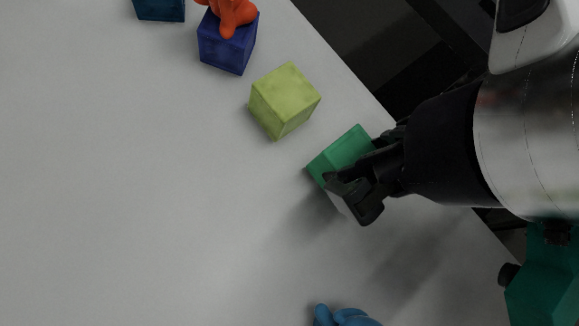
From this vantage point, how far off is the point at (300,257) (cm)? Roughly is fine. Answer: 33
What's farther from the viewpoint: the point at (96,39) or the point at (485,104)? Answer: point at (96,39)
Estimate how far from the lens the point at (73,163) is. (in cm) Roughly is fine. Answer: 32
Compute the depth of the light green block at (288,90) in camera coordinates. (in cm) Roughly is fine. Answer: 33
